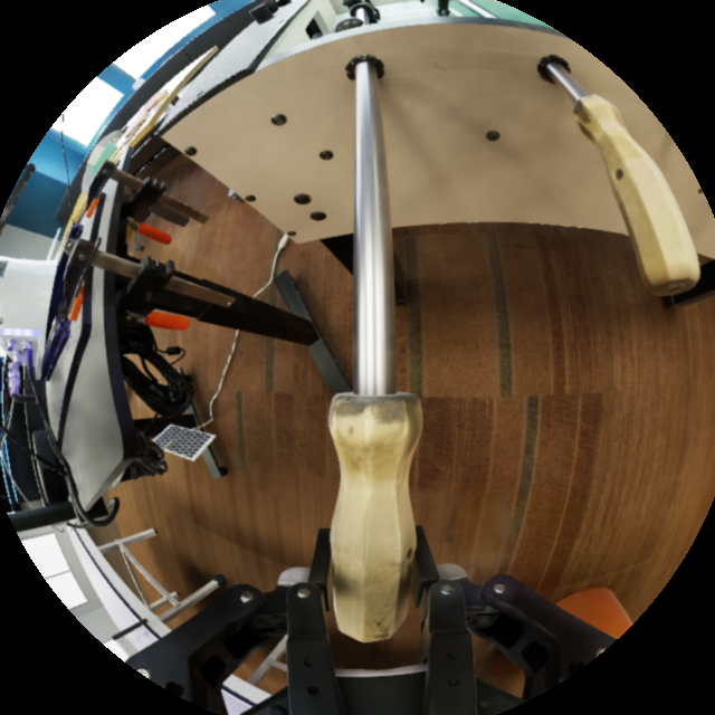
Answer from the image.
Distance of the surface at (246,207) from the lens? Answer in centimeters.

120.3cm

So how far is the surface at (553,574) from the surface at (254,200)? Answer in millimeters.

1515mm

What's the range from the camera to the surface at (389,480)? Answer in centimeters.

8.3cm

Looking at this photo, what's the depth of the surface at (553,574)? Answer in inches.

24.4in

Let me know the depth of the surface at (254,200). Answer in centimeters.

27.9cm

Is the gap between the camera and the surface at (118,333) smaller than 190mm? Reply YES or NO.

NO

